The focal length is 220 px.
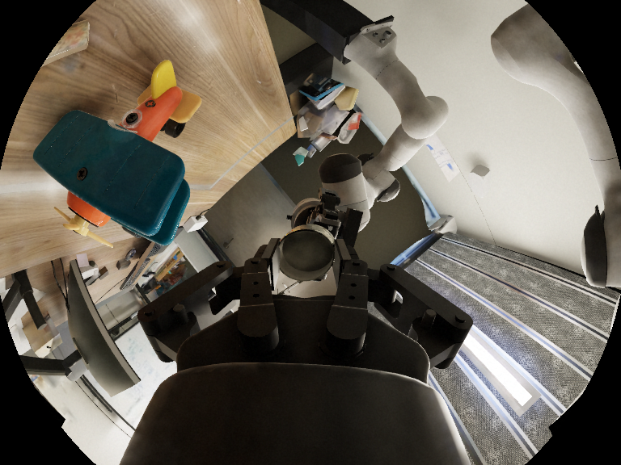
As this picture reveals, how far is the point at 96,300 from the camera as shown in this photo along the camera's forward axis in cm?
72.8

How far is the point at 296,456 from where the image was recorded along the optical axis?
0.014 m

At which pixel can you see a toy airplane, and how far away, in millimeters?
[97,180], 150 millimeters

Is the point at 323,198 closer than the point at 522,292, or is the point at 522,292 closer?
the point at 323,198

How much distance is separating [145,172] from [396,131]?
2.395ft

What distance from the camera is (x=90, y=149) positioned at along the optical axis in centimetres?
14.9

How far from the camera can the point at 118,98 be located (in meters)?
0.201

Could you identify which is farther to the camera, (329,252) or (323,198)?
(323,198)

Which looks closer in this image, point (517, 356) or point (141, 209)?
point (141, 209)

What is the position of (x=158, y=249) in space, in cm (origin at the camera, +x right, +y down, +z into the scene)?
(-82.3, 9.0, 98.5)

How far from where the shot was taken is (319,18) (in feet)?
1.473

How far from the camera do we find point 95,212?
0.537ft

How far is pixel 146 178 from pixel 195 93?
284mm

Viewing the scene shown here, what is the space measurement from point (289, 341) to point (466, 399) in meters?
1.316

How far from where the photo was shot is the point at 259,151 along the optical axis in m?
0.922

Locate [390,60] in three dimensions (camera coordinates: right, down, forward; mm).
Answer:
(242, -516, 482)

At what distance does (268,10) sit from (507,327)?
2.475 m

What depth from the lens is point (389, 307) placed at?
0.106 m
